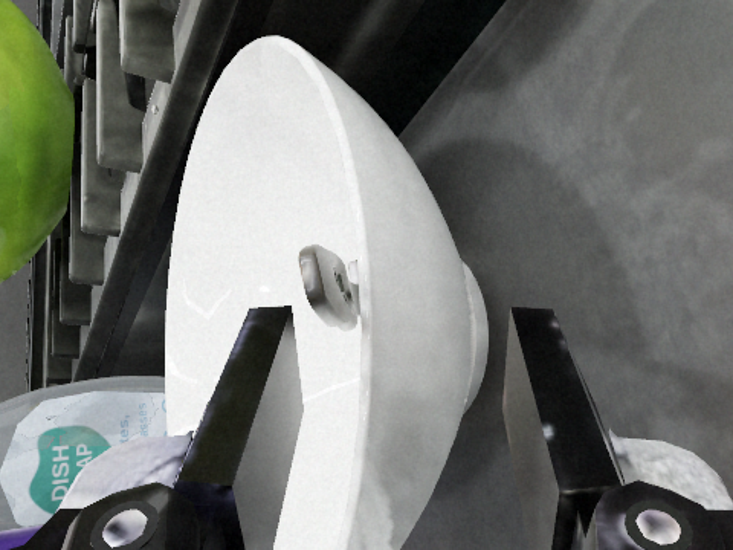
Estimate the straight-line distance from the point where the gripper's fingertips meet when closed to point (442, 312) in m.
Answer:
0.043

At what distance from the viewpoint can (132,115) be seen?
28.9 cm

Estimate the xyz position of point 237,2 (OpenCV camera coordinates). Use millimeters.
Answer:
(-40, -85, 206)

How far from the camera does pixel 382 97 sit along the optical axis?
257 mm

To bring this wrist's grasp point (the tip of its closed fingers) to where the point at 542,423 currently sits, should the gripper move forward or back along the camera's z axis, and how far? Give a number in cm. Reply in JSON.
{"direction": "back", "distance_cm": 3.0}

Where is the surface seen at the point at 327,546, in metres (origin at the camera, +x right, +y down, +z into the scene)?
(-0.012, 0.086, 0.208)

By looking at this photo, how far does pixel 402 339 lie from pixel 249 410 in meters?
0.055

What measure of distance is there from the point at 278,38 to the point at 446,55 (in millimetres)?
90

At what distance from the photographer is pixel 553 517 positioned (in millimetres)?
69

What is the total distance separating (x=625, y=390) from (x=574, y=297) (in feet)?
0.096

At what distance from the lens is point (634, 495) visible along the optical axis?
6.1cm

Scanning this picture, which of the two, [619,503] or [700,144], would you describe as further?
[700,144]

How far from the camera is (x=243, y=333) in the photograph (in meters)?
0.093

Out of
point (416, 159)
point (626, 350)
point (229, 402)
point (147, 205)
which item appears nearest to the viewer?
point (229, 402)

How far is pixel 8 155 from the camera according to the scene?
33.4 cm

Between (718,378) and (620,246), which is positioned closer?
(718,378)

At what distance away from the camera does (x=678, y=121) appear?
0.149 meters

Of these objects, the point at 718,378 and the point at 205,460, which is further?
the point at 718,378

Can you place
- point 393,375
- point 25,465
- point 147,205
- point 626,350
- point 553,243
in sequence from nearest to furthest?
1. point 393,375
2. point 626,350
3. point 553,243
4. point 147,205
5. point 25,465

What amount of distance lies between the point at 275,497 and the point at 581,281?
115 mm

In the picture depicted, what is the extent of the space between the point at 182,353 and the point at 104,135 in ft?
0.316

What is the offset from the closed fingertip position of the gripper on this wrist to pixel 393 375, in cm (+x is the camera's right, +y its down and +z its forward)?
(0.0, 0.7, 2.3)

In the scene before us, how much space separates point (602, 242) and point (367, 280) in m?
0.077

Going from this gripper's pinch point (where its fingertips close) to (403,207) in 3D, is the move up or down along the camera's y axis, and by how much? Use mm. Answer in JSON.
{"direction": "up", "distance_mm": 28}

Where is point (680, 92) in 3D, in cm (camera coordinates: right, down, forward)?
(7.4, -4.3, 14.9)

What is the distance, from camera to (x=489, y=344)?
208mm

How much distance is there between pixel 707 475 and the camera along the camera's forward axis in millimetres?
69
